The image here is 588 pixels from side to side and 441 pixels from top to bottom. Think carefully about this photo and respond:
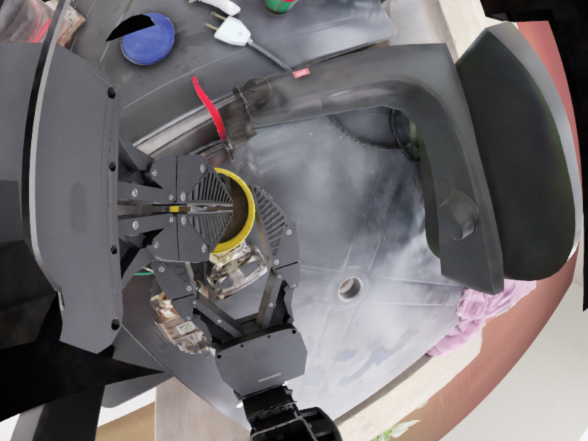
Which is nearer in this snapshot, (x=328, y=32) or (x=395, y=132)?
(x=328, y=32)

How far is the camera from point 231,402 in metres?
0.460

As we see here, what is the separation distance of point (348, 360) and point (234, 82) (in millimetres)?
539

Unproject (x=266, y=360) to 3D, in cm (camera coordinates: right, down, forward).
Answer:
(-2.5, 12.3, 22.7)

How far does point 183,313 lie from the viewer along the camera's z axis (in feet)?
0.725

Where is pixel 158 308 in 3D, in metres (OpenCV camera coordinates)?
(-0.171, 0.109, 0.317)

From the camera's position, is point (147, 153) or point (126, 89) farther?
point (147, 153)

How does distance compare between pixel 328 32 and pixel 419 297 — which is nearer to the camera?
pixel 328 32

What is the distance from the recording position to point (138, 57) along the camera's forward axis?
0.267m

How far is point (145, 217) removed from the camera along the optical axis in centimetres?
10.7

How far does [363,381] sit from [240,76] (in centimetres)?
64.6

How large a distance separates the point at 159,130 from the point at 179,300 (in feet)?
0.700

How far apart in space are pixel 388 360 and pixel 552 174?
0.545 metres

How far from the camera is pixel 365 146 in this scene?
16.26 inches

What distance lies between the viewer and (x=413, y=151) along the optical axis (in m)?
0.446

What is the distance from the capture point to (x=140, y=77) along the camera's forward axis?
286 mm

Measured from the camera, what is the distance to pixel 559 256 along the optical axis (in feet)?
0.523

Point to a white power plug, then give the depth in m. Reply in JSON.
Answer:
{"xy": [234, 32], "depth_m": 0.294}
